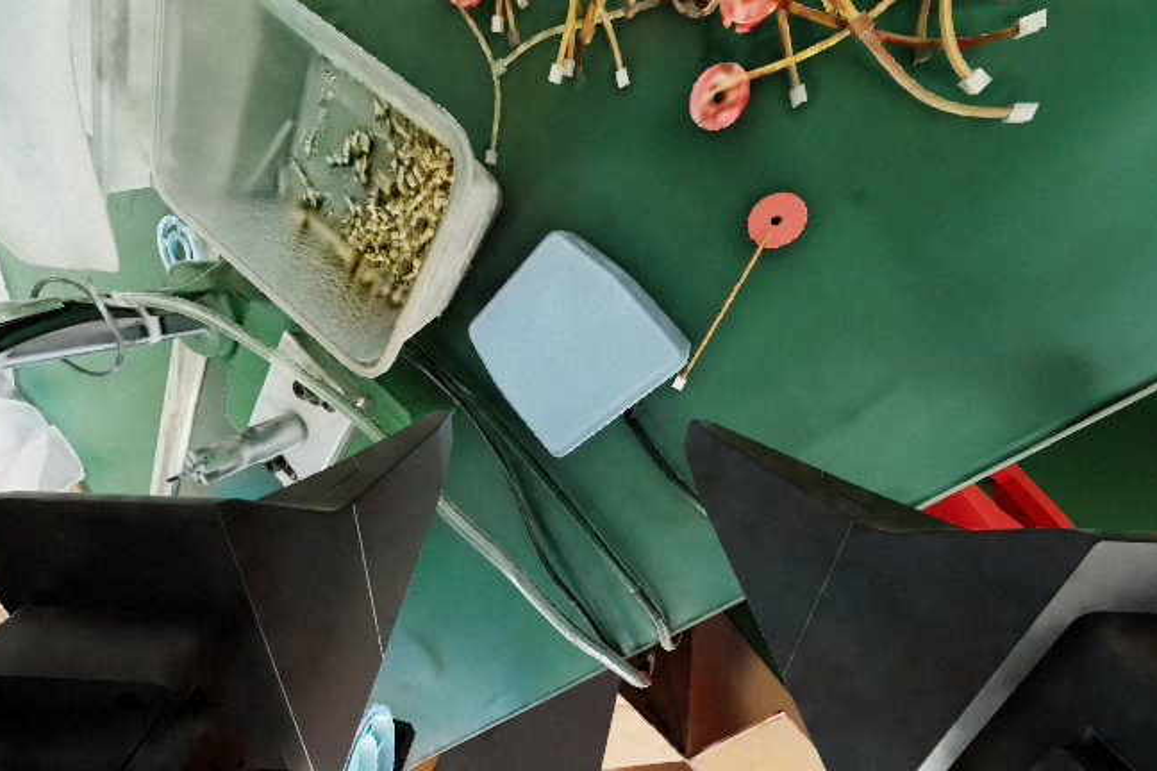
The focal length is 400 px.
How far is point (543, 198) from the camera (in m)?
0.19
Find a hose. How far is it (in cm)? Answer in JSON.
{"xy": [475, 538], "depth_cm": 19.2}
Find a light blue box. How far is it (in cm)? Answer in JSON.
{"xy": [591, 359], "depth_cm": 17.6}
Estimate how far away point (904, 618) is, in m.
0.05
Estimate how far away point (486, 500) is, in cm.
26.7
